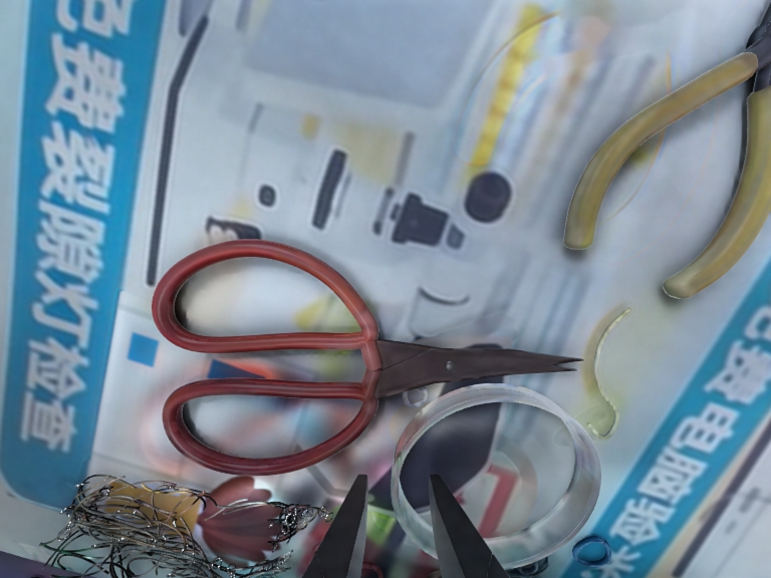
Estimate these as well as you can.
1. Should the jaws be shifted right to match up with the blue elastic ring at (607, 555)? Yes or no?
Yes.
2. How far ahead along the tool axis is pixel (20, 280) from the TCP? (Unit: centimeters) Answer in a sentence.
In the pointing direction, the distance still to close between the jaws and pixel (20, 280) is 0.9 cm.
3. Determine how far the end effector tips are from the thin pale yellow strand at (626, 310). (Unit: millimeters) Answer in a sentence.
The gap from the gripper tips to the thin pale yellow strand at (626, 310) is around 116 mm.
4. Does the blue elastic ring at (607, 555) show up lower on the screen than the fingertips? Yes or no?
Yes.
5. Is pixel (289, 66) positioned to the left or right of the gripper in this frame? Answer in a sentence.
To reach pixel (289, 66), the hand has to go left.
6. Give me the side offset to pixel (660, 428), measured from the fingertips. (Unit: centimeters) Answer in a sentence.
In the left-right direction, pixel (660, 428) is displaced from the claw by 11.5 cm right.
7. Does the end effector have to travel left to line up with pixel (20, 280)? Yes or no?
Yes.
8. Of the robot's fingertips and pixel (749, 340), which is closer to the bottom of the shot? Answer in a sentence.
The robot's fingertips are nearer the bottom of the shot than pixel (749, 340).
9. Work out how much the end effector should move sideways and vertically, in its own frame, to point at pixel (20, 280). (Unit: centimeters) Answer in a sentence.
To line the gripper up with pixel (20, 280) in its own frame, it should move 14.8 cm left and 8.6 cm up.
